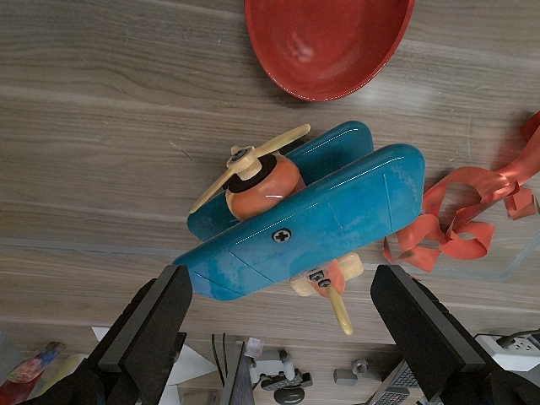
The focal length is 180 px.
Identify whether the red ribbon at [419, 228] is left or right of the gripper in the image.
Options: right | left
right
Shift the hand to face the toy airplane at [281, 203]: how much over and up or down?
0.004 m to the right, 0.004 m up
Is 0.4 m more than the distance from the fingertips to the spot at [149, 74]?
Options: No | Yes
Yes
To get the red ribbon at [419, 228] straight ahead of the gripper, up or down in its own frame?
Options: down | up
down
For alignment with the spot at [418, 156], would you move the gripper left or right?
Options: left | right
right
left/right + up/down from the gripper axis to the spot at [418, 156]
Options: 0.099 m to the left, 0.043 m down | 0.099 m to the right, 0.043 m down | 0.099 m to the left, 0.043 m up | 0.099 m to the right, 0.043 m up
0.099 m to the right, 0.043 m up
